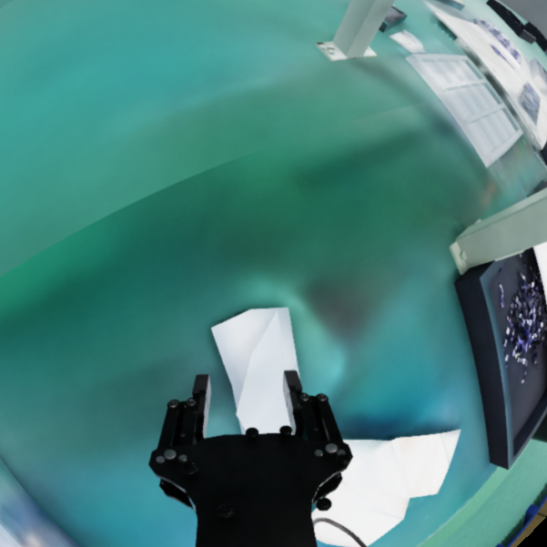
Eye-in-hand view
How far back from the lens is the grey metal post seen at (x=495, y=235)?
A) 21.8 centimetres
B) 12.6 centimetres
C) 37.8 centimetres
A
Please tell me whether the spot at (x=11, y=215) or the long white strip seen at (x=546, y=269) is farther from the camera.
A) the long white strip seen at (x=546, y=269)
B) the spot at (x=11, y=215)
A
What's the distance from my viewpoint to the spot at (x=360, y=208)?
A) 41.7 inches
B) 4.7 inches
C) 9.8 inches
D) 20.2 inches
C
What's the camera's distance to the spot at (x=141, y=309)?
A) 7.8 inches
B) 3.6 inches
A
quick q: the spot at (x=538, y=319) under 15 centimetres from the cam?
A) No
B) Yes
A
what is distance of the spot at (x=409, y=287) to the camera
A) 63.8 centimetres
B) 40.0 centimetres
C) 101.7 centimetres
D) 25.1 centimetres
D
